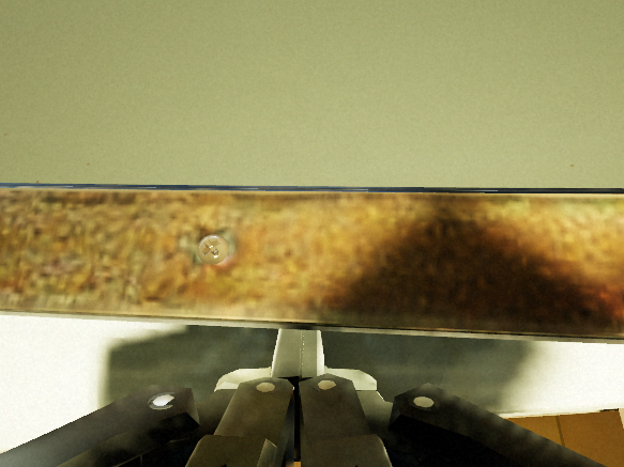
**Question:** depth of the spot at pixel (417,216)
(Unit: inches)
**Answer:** about 4.5 in

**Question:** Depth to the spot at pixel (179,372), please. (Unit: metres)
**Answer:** about 0.178 m

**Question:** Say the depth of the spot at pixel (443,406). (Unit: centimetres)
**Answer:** about 9.3 cm

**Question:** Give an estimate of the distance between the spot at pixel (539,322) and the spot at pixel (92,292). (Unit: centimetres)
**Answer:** about 10.0 cm

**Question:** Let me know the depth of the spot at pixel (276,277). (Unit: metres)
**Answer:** about 0.115 m

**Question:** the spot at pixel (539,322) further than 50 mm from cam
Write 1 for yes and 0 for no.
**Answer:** 1

